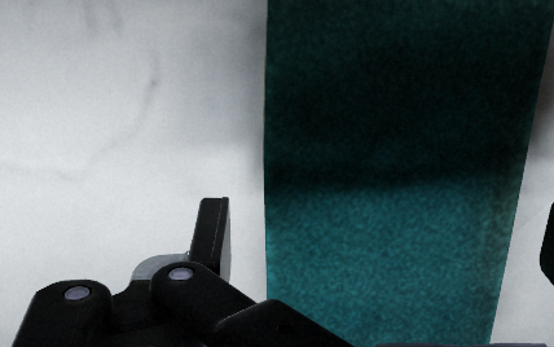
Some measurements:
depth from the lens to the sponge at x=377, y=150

approx. 15.5 cm

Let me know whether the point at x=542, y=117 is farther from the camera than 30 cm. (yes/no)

no

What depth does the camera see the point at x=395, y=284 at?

approx. 17.1 cm

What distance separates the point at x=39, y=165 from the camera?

approx. 17.6 cm

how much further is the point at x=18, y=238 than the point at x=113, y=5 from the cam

approx. 2.7 cm

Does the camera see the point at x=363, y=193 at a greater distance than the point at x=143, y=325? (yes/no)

yes

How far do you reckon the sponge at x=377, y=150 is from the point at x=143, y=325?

approx. 7.8 cm

